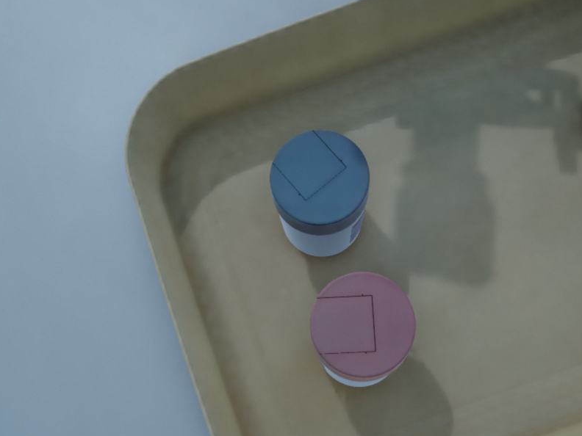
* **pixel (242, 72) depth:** 49 cm.
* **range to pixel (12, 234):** 53 cm.
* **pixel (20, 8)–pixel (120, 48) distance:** 7 cm.
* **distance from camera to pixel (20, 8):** 57 cm.
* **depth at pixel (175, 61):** 55 cm.
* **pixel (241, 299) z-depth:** 50 cm.
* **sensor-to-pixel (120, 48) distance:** 55 cm.
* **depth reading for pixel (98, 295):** 52 cm.
